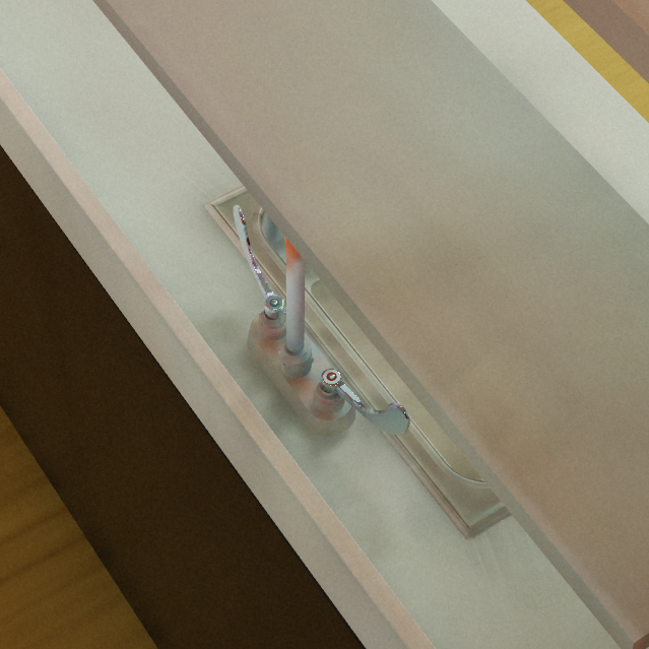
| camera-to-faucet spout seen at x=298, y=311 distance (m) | 1.67 |
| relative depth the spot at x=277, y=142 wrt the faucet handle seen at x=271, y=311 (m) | -0.45 |
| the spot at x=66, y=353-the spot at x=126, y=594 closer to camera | spot at x=66, y=353 |
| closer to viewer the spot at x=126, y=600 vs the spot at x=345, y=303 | spot at x=345, y=303 |
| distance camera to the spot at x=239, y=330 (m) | 1.82 |
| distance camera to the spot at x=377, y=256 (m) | 1.24 |
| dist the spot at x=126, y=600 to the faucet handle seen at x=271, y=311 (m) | 0.97 |
